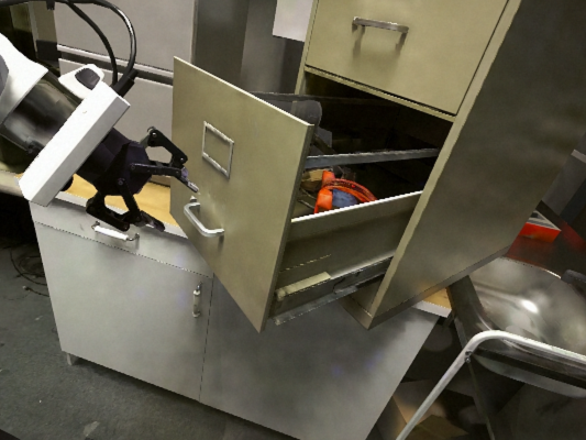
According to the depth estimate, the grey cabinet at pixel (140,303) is 1080 mm from the camera.
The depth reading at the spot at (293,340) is 1014 mm.
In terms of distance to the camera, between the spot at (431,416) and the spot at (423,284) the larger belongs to the spot at (431,416).
